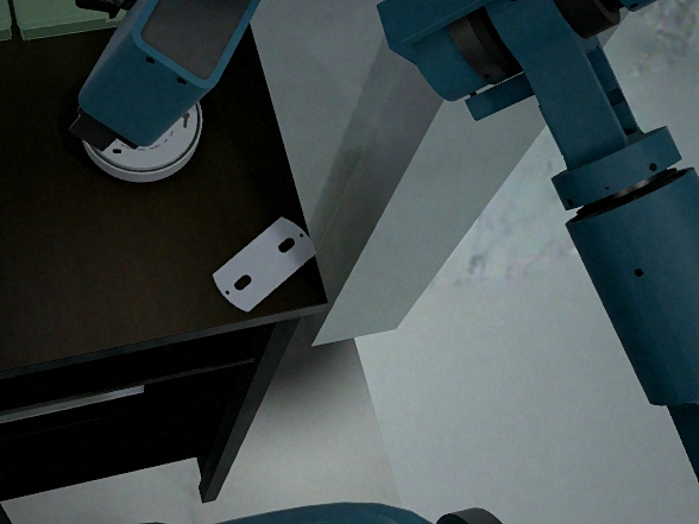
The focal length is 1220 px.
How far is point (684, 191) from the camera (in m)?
0.703
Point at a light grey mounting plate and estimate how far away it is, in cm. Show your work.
Pixel: (258, 256)
Edge pixels: (224, 298), (302, 231)
Apparent size = √((302 − 224)² + (298 − 231)²) = 103 px
Physical size ≈ 8.9 cm
Depth = focal length × physical size ÷ apparent size = 1220 × 8.9 ÷ 103 = 105.4 cm
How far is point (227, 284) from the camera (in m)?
0.997
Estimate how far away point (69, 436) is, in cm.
179.6
